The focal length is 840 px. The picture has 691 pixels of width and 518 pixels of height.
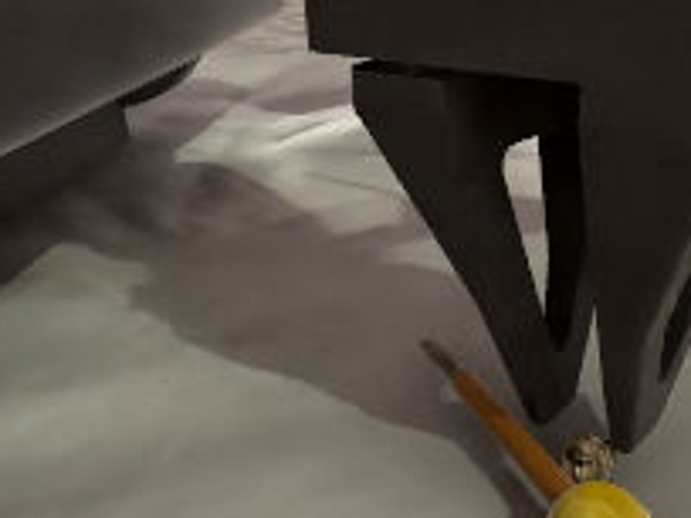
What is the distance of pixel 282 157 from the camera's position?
0.416 metres

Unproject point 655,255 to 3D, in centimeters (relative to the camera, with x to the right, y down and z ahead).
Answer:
(4.4, -0.1, 11.4)

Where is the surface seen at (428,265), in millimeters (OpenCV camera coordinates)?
(28, 2, 278)

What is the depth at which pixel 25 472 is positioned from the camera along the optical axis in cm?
19.0

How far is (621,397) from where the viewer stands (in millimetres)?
141

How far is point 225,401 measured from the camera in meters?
0.206

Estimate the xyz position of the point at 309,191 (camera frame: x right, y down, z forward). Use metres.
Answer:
(-0.013, -0.028, 0.363)

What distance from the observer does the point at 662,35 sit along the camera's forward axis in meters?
0.099

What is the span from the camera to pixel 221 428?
19.4cm

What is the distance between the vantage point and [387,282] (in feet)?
0.875

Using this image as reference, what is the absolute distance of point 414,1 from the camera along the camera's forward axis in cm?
12.4

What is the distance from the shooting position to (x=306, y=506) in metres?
0.165
